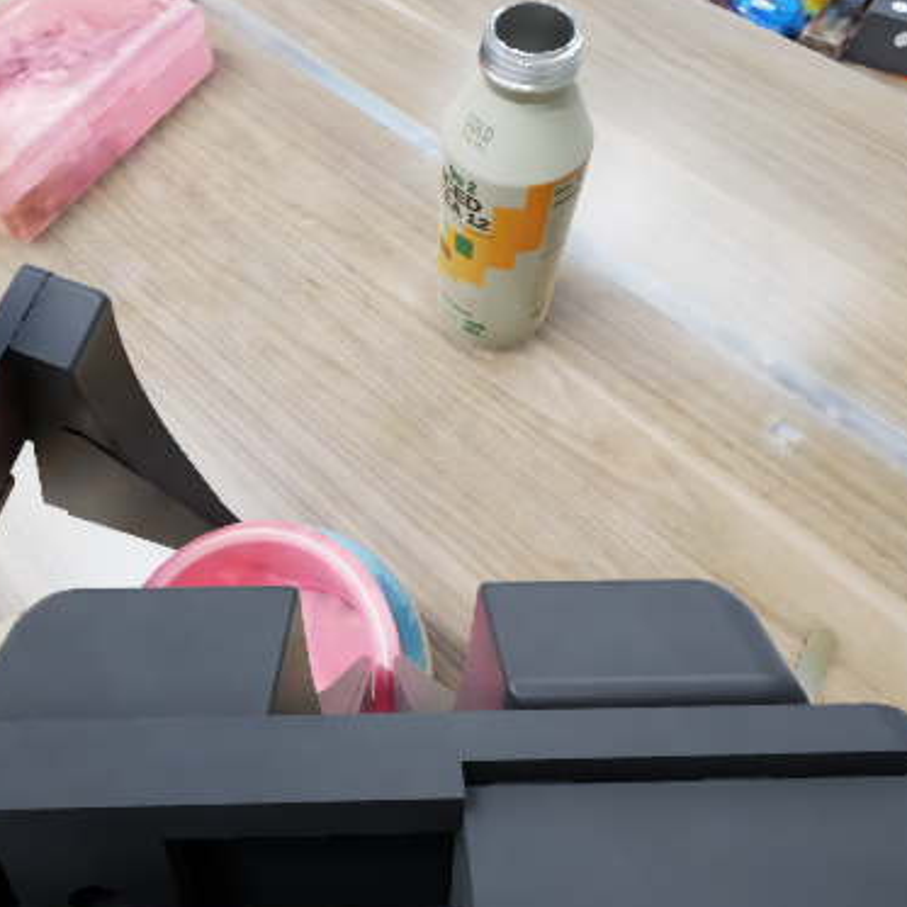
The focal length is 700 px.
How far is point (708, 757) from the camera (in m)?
0.039
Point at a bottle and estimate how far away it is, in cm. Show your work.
Location: (502, 251)
Edges: (442, 153), (580, 191)
Span in pixels = √((580 - 442)² + (191 - 153)²) = 143 px
True span ≈ 6.3 cm
Distance = focal length × true span / span in pixels = 700 × 6.3 / 143 = 30.8 cm
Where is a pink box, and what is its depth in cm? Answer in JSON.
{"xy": [79, 74], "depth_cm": 44.6}
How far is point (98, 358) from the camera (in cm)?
14.8
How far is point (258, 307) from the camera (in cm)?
42.0
